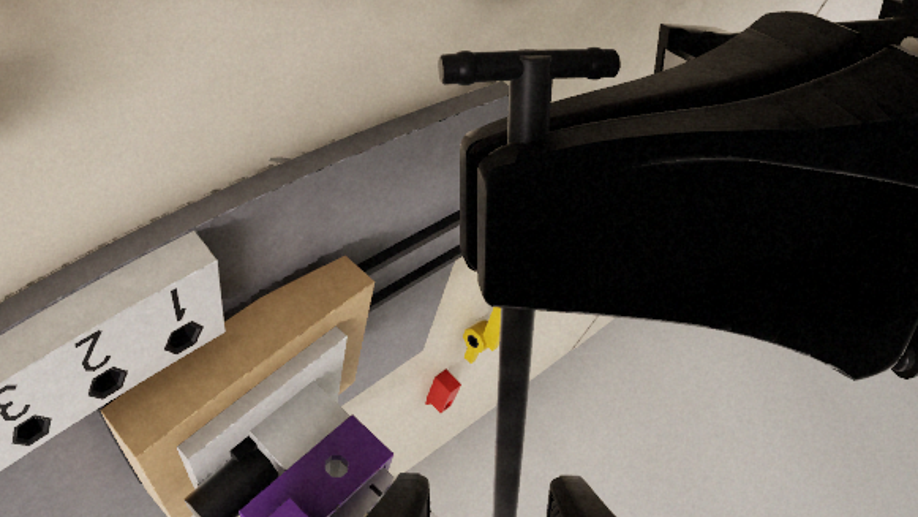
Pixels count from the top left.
Need depth of the grey board at (x=89, y=445) from the camera. I need it in cm. Roughly is fine.
around 18 centimetres

Work out how much the end effector should move sideways and vertically to point at the surface at (x=346, y=288). I need it in cm. Roughly is fine.
5 centimetres to the left, then 2 centimetres up

For the black cylinder at (x=248, y=460), what's the left/right correction for the gripper, in cm? Roughly is fine.
8 centimetres to the left

Please report the up or down distance, in the wrist camera image, between the gripper's pointing line and the surface at (x=37, y=76). I need it in cm. Roughly is fine.
9 centimetres up

If we only count the gripper's forward direction, how far is the black cylinder at (x=248, y=460) from the fingertips, in cm? Roughly is fine.
around 7 centimetres

